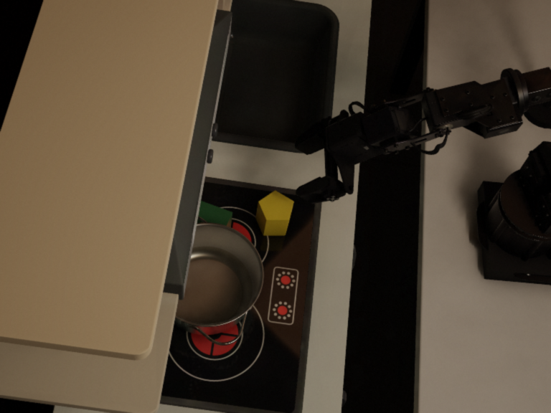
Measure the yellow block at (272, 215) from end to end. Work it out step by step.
Real span ≈ 5.3 cm
Opposite edges: (268, 235), (278, 192)
Apparent span = √((278 − 268)² + (235 − 192)²) = 44 px
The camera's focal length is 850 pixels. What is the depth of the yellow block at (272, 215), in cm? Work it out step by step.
Distance = focal length × real span / apparent span = 850 × 5.3 / 44 = 102.4 cm
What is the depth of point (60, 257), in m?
0.511
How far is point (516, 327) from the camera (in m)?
1.086
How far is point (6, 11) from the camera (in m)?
1.802
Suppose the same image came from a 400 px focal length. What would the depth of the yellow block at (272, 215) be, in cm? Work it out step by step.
Distance = focal length × real span / apparent span = 400 × 5.3 / 44 = 48.2 cm
